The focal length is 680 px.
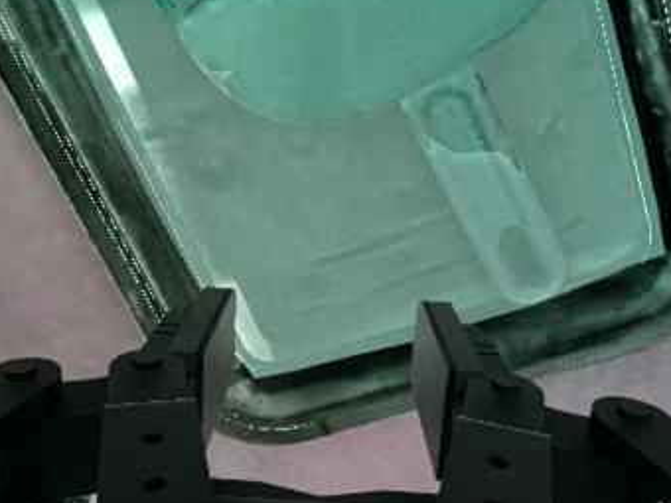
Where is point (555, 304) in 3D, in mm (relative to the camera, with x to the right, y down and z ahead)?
(73, 17, 230)

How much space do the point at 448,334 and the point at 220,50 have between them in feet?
0.355

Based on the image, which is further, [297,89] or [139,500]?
[297,89]

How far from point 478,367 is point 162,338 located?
60 mm

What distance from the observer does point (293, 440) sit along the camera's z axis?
236 mm

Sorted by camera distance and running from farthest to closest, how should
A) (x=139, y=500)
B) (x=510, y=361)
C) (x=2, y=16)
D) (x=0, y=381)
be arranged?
(x=510, y=361) > (x=2, y=16) > (x=0, y=381) > (x=139, y=500)

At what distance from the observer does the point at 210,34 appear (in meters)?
0.189

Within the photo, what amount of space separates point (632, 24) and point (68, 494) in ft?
0.600

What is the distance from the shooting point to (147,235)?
0.214 metres

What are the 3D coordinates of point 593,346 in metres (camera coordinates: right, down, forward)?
(0.082, 0.030, 0.221)

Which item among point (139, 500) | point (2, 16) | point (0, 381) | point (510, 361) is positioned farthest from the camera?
point (510, 361)

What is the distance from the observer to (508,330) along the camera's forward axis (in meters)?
0.230

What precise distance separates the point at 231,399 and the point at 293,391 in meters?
0.021

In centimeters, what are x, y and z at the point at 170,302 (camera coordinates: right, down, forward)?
(-5.4, 1.6, 21.9)

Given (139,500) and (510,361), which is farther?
(510,361)

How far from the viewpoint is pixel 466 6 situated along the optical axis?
0.611 ft

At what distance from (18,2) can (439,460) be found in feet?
0.538

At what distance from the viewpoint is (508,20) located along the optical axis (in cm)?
18.7

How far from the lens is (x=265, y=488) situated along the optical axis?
0.087 metres

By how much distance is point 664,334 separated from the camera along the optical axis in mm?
220

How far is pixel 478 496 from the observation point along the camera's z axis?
3.03 inches

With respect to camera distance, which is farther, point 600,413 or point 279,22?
point 279,22
